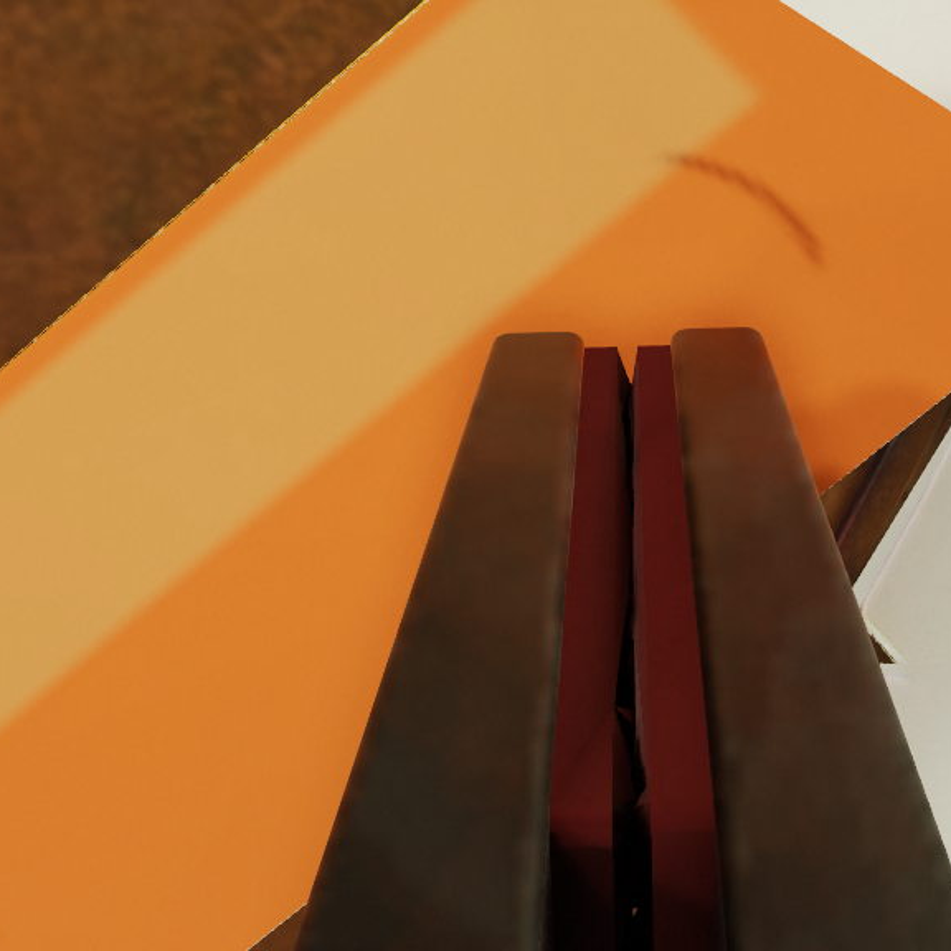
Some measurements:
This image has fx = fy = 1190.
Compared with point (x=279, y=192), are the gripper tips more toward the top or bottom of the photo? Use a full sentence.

The gripper tips are closer to the bottom edge than point (x=279, y=192).

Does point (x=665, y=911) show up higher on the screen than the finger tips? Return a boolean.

False.

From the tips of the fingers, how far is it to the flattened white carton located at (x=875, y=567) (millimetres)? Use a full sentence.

From the end effector fingertips to the flattened white carton located at (x=875, y=567) it is 400 millimetres.

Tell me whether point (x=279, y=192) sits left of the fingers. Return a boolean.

True

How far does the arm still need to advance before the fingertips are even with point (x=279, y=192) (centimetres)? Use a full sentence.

The along-axis distance from the fingertips to point (x=279, y=192) works out to 2.2 centimetres.

